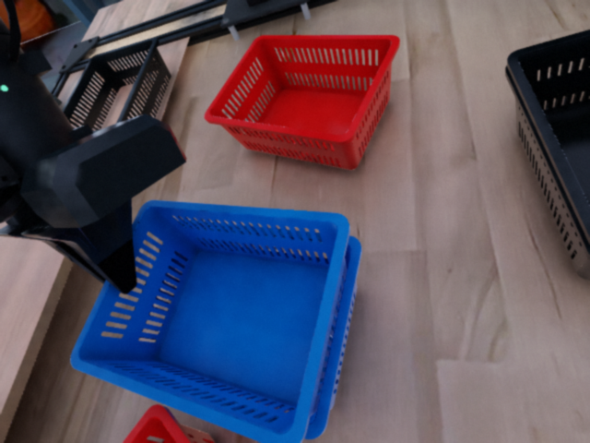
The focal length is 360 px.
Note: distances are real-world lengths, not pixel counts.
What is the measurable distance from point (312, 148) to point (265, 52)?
143 mm

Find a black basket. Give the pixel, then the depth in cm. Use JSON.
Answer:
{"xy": [151, 43], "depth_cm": 46.0}

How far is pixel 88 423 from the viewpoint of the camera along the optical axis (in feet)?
0.987

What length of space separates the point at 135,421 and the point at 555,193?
1.141ft

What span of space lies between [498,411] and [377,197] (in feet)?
0.559

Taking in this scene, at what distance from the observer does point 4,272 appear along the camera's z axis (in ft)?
1.194

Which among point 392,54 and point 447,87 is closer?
point 392,54

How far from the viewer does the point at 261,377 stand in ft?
0.758

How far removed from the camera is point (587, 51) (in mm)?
237

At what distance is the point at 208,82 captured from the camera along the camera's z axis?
47.8 cm

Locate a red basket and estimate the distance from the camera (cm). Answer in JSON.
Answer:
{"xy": [313, 132], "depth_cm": 28.2}

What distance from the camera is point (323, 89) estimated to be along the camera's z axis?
38.4cm

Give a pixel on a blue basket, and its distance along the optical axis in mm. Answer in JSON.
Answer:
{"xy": [339, 342], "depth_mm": 200}

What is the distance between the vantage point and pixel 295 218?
206 mm

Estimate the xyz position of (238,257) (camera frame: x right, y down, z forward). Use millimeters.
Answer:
(-44, 28, 280)

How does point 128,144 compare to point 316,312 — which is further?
point 316,312

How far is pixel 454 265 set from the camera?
0.259m

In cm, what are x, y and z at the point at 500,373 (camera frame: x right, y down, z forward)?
(12.6, 9.3, 22.0)

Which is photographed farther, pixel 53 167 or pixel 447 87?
pixel 447 87

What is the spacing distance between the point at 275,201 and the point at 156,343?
159 mm
